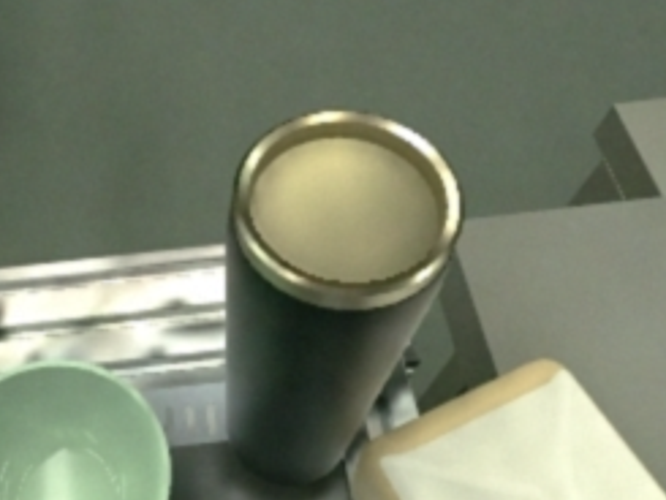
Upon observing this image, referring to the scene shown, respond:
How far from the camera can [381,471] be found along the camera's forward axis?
0.895 feet

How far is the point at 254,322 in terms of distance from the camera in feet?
0.640

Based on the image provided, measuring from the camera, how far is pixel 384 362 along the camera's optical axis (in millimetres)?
213

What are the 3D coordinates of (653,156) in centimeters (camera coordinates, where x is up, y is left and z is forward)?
(5.4, -18.8, 47.2)

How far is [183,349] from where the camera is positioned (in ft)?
1.208

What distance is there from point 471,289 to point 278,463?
16.1cm

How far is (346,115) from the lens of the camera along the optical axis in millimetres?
198

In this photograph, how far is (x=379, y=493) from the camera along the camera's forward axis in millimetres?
280

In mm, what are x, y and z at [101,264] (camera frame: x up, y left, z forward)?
(-10, 141, 388)

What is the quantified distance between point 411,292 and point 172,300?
23.6 cm

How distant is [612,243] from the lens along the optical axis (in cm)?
43.2

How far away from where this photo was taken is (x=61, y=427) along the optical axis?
1.050 ft

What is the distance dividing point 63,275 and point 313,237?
0.253 m
